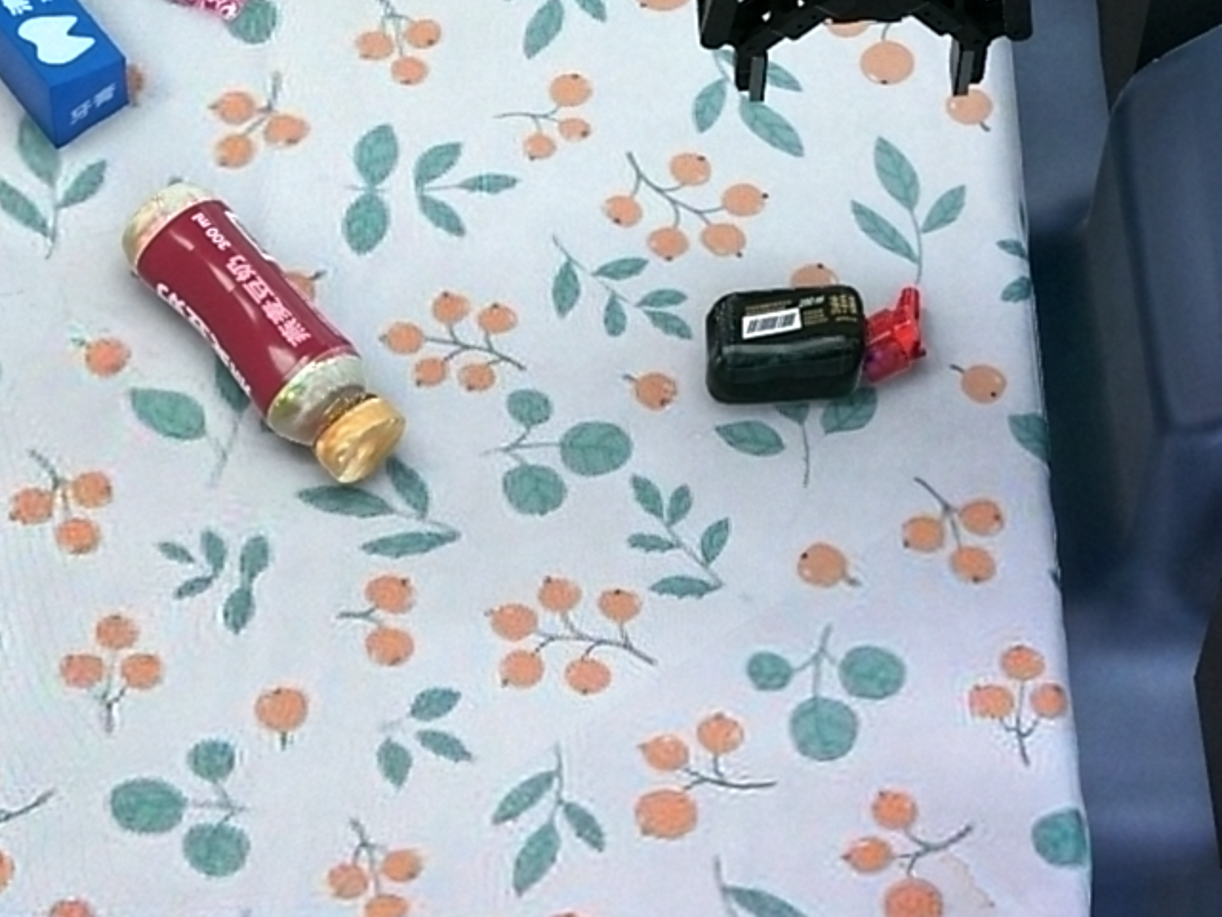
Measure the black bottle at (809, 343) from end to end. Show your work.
Real size ~ 8.0 cm
Opposite edges: (705, 350), (867, 340)
Size in the image = sqrt((867 - 705)**2 + (350 - 340)**2) = 162 px
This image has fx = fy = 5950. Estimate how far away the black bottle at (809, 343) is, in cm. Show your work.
Distance = focal length * real size / size in the image = 5950 * 8.0 / 162 = 293.8 cm
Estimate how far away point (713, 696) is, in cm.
287.6
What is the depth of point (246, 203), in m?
3.034
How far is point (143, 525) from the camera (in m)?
2.928
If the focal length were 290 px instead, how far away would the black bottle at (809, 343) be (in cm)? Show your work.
Distance = focal length * real size / size in the image = 290 * 8.0 / 162 = 14.3 cm
